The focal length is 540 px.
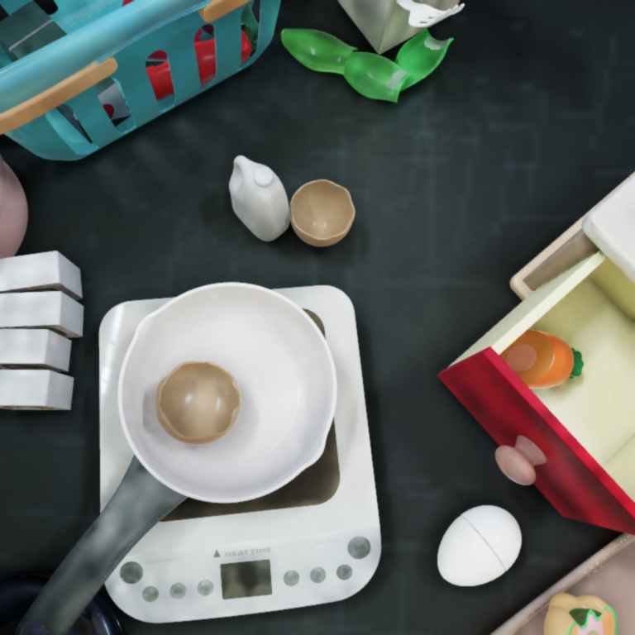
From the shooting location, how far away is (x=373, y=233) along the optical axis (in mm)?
381

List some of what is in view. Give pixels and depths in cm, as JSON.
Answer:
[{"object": "white pan", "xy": [231, 325], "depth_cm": 32.2}, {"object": "green toy vegetable", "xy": [308, 50], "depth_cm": 40.3}, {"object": "brown eggshell", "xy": [320, 220], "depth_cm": 37.8}, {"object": "small white toy jug", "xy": [262, 217], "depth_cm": 33.6}]

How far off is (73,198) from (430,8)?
0.270 metres

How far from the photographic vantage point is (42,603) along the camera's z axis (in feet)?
0.816

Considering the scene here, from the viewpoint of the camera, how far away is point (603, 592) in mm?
330

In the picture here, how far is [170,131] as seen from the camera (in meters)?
0.392

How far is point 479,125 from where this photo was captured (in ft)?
1.328

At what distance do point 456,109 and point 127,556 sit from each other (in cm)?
37.1

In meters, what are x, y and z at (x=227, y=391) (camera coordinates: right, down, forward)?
(-0.051, 0.042, 0.308)

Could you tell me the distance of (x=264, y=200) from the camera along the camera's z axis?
0.320m

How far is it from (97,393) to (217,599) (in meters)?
0.145

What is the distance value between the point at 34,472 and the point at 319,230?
0.239 m

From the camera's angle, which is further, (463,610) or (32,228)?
(32,228)

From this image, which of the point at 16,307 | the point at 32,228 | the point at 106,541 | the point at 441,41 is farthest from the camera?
the point at 441,41

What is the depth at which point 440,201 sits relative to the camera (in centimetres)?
38.9

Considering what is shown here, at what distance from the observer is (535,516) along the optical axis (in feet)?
1.120

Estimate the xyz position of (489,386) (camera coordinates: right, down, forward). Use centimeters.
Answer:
(9.1, 3.6, 28.5)

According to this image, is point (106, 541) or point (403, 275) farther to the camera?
point (403, 275)
